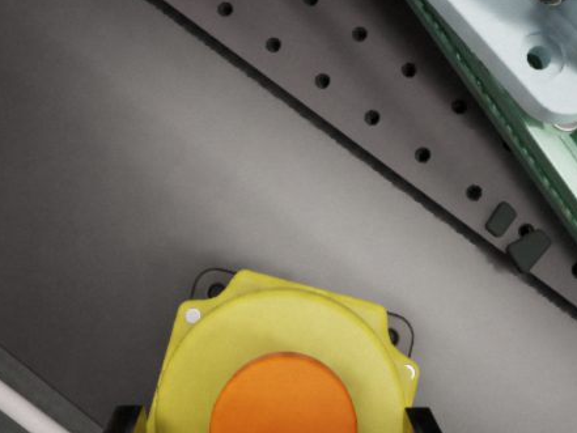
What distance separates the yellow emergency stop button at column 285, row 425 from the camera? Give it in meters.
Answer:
0.167 meters
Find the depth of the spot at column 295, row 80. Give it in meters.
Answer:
0.266 meters
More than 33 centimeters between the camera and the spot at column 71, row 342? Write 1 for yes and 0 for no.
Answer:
0
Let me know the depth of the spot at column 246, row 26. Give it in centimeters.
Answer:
26.9 centimeters
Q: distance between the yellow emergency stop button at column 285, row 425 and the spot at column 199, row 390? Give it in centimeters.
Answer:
4.0 centimeters
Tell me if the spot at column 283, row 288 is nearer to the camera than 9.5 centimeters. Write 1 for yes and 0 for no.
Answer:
0
